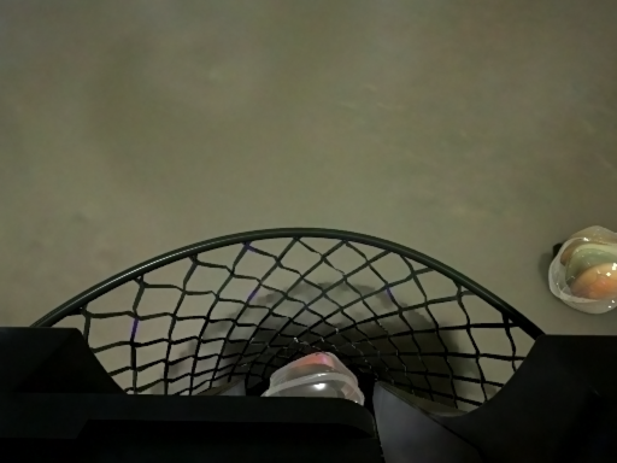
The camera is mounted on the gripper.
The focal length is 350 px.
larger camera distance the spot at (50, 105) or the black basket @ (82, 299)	spot at (50, 105)
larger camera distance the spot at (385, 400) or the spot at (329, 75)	spot at (329, 75)
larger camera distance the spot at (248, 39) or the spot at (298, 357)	spot at (248, 39)
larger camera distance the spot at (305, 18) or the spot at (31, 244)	spot at (305, 18)
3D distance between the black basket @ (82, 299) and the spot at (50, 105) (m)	0.243
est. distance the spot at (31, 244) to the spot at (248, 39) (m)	0.212
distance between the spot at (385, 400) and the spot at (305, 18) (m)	0.291
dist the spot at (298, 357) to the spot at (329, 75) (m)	0.201
